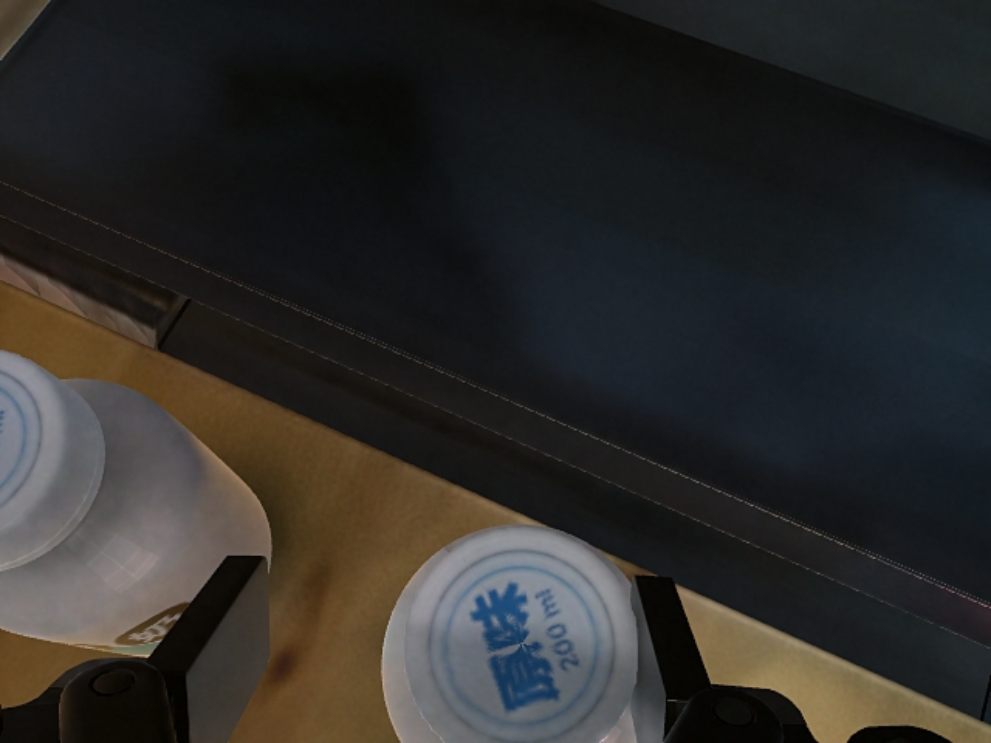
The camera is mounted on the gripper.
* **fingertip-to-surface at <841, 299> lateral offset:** Right by 0.21m.
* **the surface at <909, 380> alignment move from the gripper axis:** Right by 0.24m, down by 0.05m.
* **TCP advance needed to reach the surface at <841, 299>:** 0.39m.
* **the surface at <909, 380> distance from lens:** 0.52m.
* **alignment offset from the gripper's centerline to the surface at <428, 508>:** Left by 0.02m, down by 0.03m.
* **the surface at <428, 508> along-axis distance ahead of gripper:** 0.11m.
